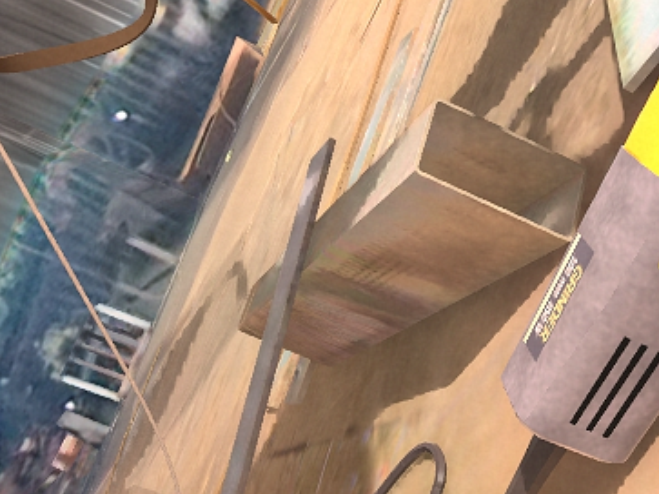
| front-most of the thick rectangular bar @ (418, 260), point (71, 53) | The thick rectangular bar @ (418, 260). |
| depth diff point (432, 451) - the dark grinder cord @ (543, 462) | 15.6 centimeters. |
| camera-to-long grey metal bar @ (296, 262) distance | 62.8 centimeters. |
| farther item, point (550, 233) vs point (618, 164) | Point (550, 233). |
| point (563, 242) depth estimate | 47.9 centimeters. |
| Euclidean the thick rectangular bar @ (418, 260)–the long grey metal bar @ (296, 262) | 10.6 centimeters. |
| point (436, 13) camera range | 98.1 centimeters. |
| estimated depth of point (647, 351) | 32.8 centimeters. |
